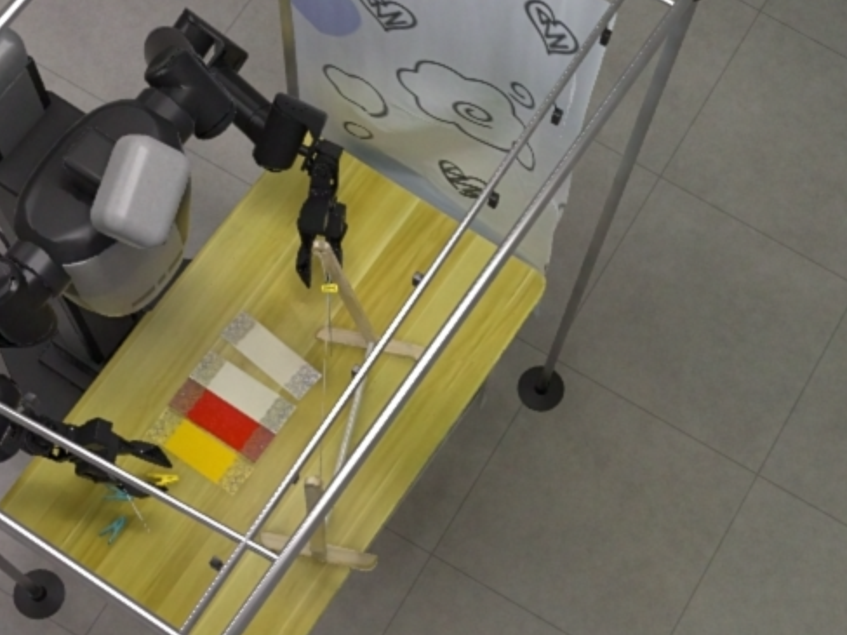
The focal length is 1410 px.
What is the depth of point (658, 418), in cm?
356.9
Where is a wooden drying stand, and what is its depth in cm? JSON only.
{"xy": [369, 341], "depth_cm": 275.9}
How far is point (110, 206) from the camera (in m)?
2.049
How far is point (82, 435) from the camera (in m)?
2.370
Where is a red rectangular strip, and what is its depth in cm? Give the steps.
Position in the image: (230, 428)
Edges: (177, 390), (264, 448)
Span in the image = √((264 - 177)² + (448 - 390)²) = 105 px
Physical span ≈ 20.6 cm
Depth = focal length · physical span / span in the image = 1410 · 20.6 / 105 = 276.6 cm
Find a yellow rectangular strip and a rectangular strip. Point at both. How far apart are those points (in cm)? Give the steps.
Yellow rectangular strip: at (190, 442), depth ≈ 270.0 cm
Rectangular strip: at (291, 378), depth ≈ 274.9 cm
Difference across the image ≈ 22.6 cm
Depth difference = 274.9 - 270.0 = 4.9 cm
Total distance = √(difference across the image² + depth difference²) = √(22.6² + 4.9²) = 23.1 cm
